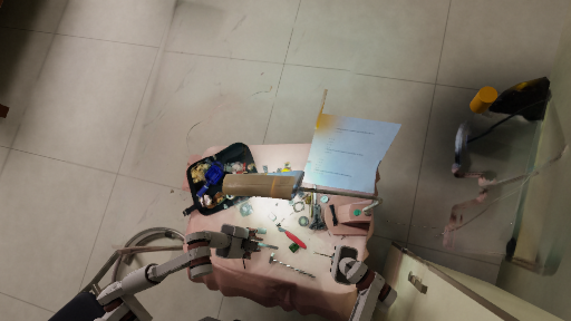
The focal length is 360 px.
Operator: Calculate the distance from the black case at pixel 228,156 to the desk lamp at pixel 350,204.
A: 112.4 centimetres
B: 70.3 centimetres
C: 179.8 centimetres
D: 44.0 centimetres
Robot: D
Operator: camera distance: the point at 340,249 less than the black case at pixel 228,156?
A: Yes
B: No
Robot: A
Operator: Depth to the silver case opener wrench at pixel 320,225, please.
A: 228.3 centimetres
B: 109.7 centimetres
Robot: B
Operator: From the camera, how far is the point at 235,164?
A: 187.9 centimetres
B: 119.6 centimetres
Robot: B
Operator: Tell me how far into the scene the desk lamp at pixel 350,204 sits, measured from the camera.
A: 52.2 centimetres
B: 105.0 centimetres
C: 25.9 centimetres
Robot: B
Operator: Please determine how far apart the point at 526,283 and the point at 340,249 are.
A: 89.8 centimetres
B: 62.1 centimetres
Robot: B
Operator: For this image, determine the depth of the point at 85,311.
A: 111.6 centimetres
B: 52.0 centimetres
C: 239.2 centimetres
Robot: A
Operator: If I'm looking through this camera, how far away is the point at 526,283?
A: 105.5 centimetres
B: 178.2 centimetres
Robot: A
